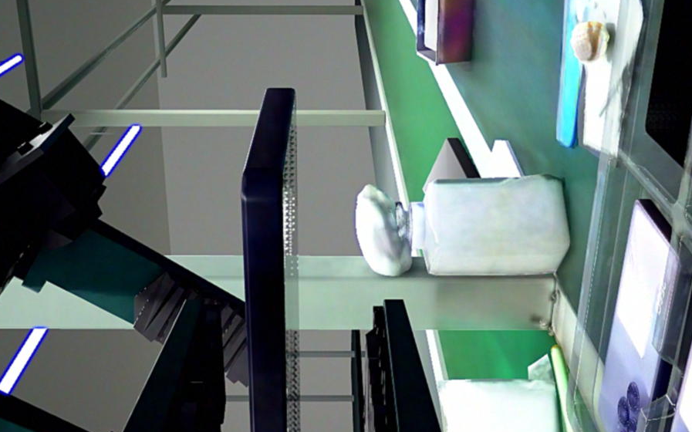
3D dist the white wad @ (x=380, y=255) to pixel (x=625, y=399) (cm): 25.7
farther target (the phone @ (x=271, y=391), the white bottle @ (x=457, y=215)): white bottle
range pixel (x=538, y=91) to the phone @ (x=271, y=391) (cm): 67.7
foreground pick, pixel (x=625, y=399) vs the white wad @ (x=380, y=255): pixel (x=625, y=399)
